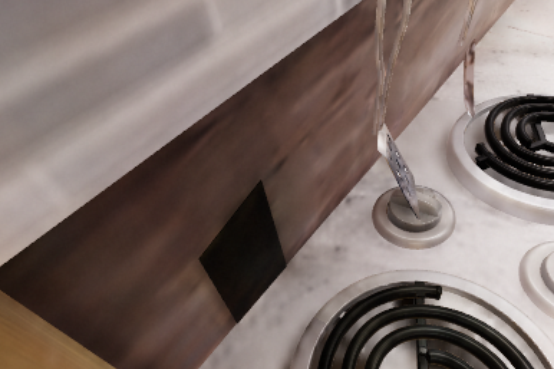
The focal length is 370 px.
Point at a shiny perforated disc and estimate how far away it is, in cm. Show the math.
Pixel: (468, 63)
Endpoints: (469, 46), (469, 113)
Size in the image = 113 - 46 = 67 px
True size ~ 3.8 cm
Distance from the camera = focal length * true size / size in the image = 370 * 3.8 / 67 = 21.0 cm
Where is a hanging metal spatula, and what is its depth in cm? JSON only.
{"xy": [399, 164], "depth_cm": 17.9}
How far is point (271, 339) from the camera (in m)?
0.21
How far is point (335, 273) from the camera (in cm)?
23.3
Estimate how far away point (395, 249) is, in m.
0.24
